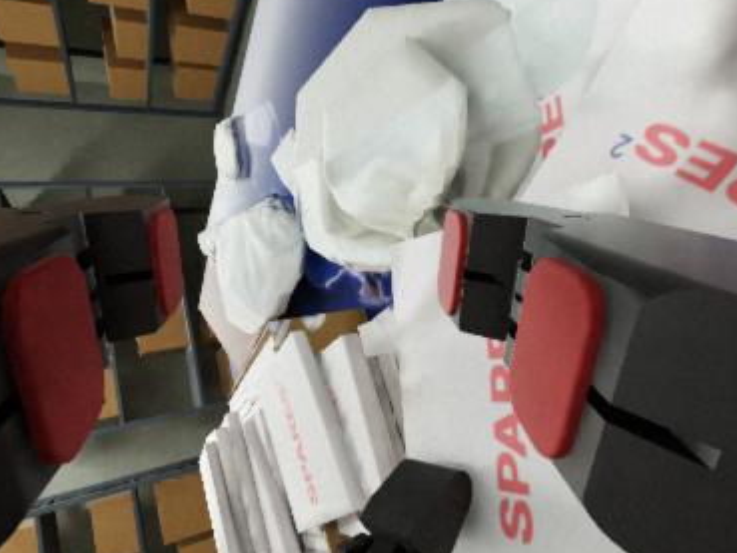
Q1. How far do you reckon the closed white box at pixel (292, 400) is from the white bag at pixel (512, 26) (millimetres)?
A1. 388 mm

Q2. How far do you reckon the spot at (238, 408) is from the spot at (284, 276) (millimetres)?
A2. 284 mm

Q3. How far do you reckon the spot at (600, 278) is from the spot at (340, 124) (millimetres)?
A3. 366 mm

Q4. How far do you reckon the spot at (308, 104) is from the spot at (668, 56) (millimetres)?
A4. 433 mm

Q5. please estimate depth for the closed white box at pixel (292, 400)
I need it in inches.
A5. 18.5 in

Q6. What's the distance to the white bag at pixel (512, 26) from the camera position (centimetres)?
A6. 30.7 cm

